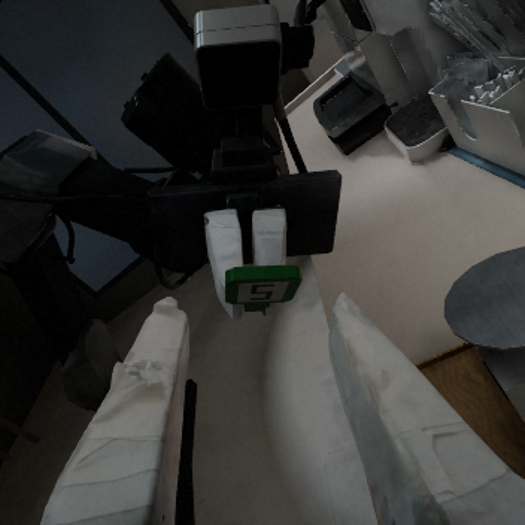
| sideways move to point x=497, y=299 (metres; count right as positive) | +0.156 |
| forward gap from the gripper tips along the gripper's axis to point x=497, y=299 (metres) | 0.086 |
